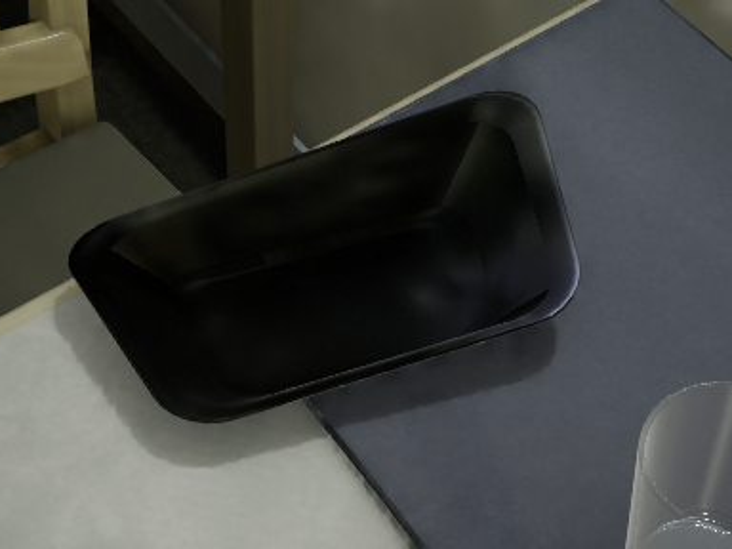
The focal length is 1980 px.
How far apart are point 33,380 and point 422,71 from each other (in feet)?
2.663

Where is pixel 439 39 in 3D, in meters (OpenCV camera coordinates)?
(0.061, -0.194, 1.636)

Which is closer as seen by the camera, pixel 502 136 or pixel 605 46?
pixel 502 136

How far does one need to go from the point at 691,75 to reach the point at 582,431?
0.809 ft

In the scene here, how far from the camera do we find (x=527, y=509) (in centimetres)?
88.9

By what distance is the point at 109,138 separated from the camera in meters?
1.425

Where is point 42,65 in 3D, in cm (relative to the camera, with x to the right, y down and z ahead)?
(-22.0, -14.2, 135.5)

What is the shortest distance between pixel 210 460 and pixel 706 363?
0.240 meters

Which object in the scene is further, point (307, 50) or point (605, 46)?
point (307, 50)

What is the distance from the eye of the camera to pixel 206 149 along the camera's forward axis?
2.050 metres

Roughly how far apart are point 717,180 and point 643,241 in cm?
6.0

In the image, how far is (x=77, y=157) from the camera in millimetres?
1412

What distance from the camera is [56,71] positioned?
1.361 meters

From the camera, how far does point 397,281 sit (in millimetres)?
967

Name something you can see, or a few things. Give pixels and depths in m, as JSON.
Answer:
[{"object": "black tray", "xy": [450, 265], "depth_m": 0.974}]

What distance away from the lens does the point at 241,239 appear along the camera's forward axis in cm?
96.4

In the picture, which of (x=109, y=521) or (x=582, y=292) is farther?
(x=582, y=292)

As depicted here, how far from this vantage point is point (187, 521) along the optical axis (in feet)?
2.908
